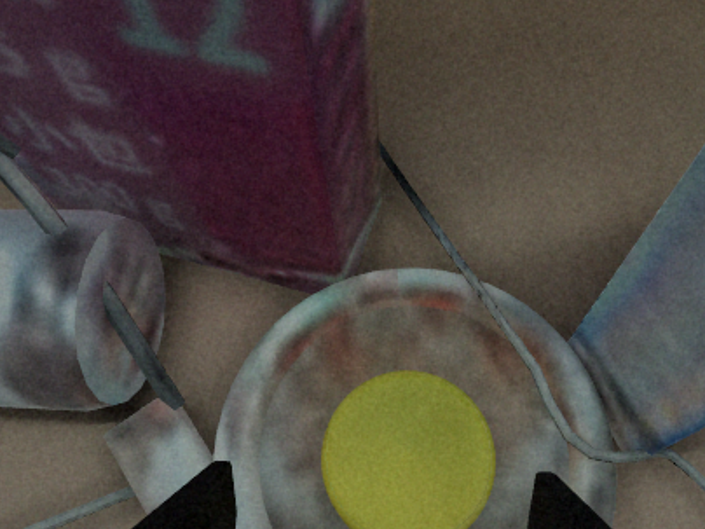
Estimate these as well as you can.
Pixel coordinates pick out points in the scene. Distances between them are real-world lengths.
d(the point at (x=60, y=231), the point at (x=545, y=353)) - 12.8 cm
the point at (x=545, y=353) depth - 16.0 cm
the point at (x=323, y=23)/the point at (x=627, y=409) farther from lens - the point at (x=627, y=409)
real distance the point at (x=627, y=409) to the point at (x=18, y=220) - 16.1 cm
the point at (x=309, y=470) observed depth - 15.4 cm
